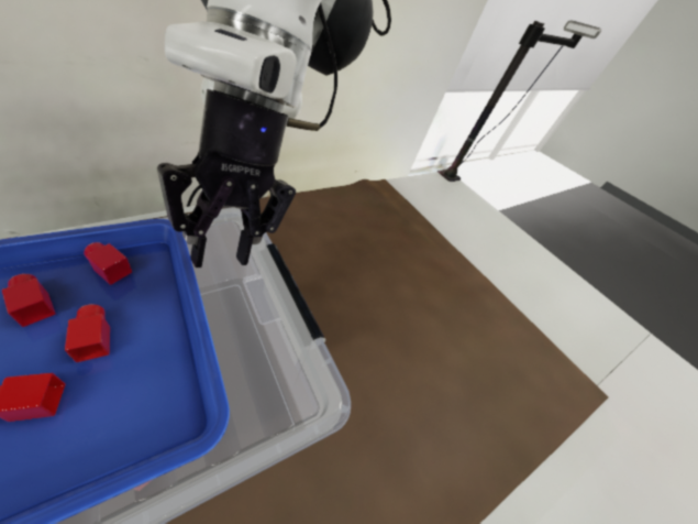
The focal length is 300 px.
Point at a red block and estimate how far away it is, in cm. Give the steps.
Position in the image: (25, 304)
Edge pixels: (16, 275), (35, 322)
Span in pixels = √((35 - 16)² + (322 - 275)²) = 51 px
Physical span ≈ 6.0 cm
Distance from the camera = focal length · physical span / span in pixels = 300 · 6.0 / 51 = 35.3 cm
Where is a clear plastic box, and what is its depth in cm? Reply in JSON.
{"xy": [318, 338], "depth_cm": 39.8}
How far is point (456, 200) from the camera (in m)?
1.035
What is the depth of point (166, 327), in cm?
37.4
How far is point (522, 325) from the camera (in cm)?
71.2
